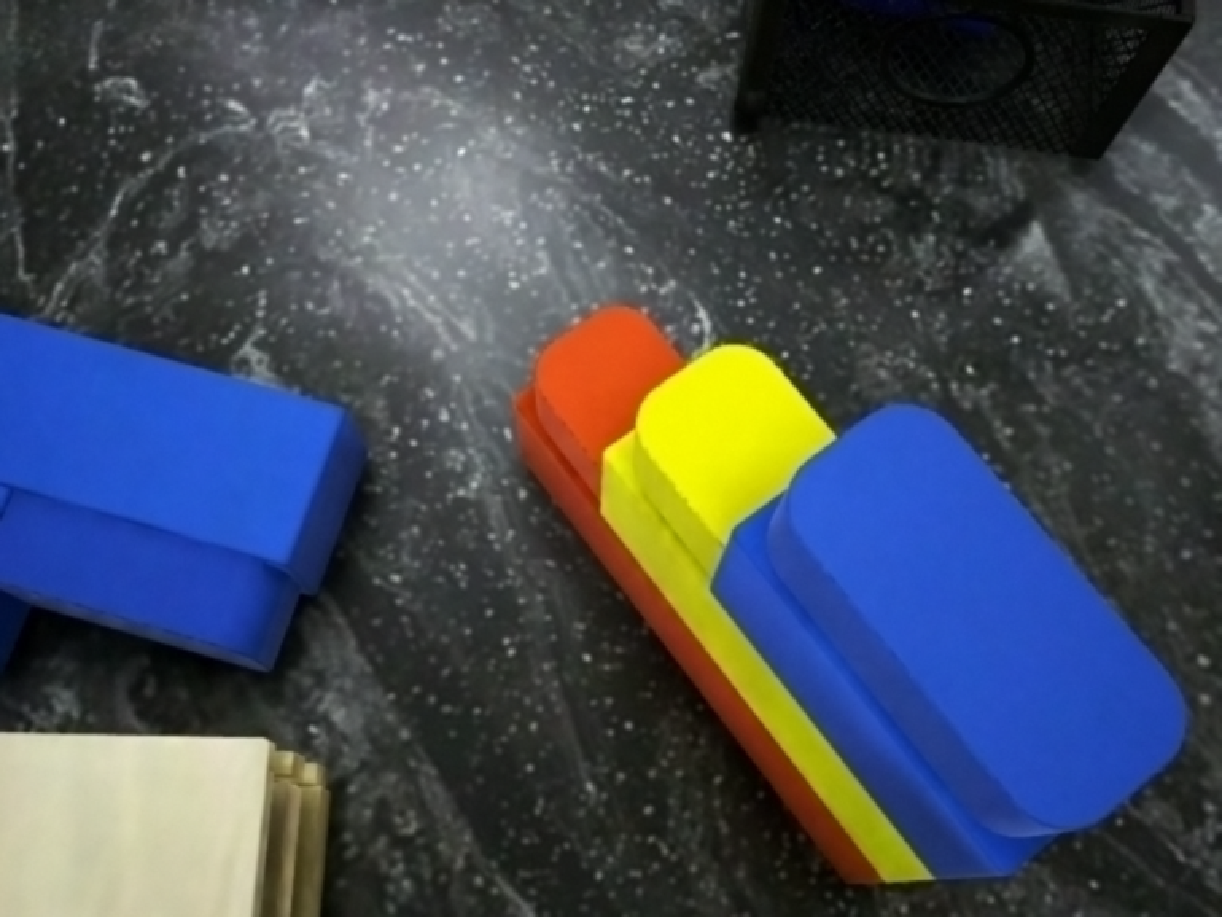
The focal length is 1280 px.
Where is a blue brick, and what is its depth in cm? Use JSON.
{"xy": [899, 671], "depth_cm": 17.2}
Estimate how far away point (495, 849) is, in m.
0.289
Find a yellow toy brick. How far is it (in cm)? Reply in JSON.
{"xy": [727, 398], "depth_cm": 22.1}
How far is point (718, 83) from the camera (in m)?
0.356
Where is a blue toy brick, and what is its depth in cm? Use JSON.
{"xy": [231, 467], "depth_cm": 28.3}
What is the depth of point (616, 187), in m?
0.345
